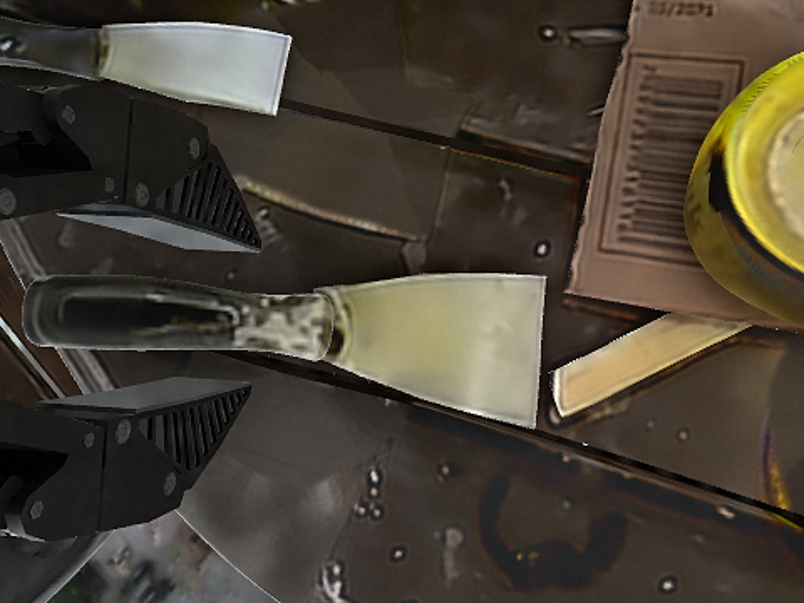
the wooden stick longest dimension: 63 mm
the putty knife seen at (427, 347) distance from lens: 217 mm
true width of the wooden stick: 16 mm
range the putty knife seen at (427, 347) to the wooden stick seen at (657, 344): 83 mm
